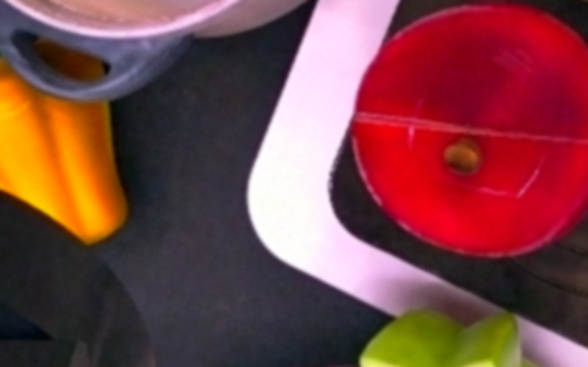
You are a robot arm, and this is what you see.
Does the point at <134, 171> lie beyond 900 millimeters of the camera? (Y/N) N.
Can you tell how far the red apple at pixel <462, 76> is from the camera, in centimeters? 23.0 centimeters.
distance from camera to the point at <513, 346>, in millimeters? 259 millimeters.
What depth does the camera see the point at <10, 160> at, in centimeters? 31.8 centimeters.
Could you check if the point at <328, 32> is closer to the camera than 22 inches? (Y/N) Y.
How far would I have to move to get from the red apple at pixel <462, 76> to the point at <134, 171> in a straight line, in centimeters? 14.8 centimeters.
